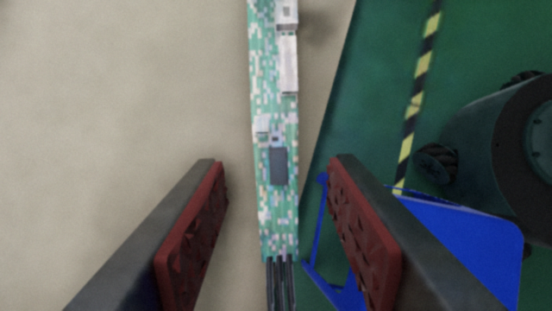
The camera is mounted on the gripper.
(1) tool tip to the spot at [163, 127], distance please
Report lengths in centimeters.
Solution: Approx. 4.3 centimeters.
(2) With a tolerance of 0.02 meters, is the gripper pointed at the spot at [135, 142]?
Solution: No.
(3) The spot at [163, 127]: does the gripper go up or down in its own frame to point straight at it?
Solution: Up.
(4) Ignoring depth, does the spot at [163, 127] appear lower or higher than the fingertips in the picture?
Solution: Higher.
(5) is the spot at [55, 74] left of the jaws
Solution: Yes.
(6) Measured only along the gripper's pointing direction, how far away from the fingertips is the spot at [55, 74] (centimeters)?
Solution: Approx. 2.0 centimeters.
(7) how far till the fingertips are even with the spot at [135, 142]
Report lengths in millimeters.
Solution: Approx. 9 millimeters.
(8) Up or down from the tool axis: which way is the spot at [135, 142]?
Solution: Up.
